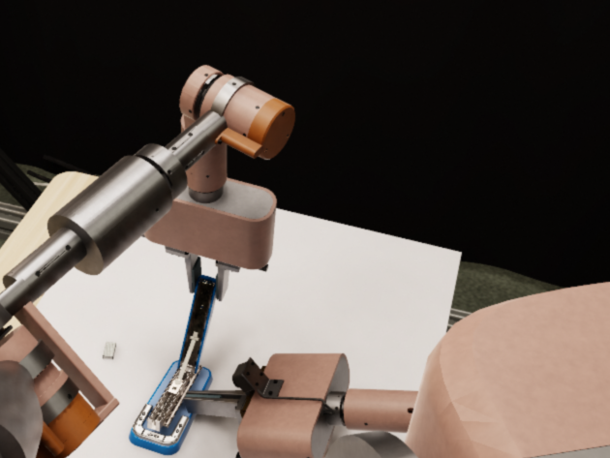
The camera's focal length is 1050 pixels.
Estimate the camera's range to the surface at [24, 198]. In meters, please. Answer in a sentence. From where the picture was taken, the surface at [24, 198] is about 2.32 meters away.
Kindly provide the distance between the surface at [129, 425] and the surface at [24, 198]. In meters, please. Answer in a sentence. The distance of the surface at [129, 425] from the surface at [24, 198] is about 1.28 meters.
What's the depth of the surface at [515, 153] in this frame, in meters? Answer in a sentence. From the look of it, the surface at [515, 153] is 2.28 meters from the camera.
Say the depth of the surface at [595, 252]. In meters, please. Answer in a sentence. From where the picture was taken, the surface at [595, 252] is about 2.37 meters away.
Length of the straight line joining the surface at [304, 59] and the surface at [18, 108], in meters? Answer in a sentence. The estimated distance from the surface at [18, 108] to the surface at [304, 59] is 0.72 meters.
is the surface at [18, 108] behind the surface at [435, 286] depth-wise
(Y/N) Y
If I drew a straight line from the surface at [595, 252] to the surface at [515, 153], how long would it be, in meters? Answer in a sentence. The 3D distance between the surface at [595, 252] and the surface at [515, 153] comes to 0.30 meters.
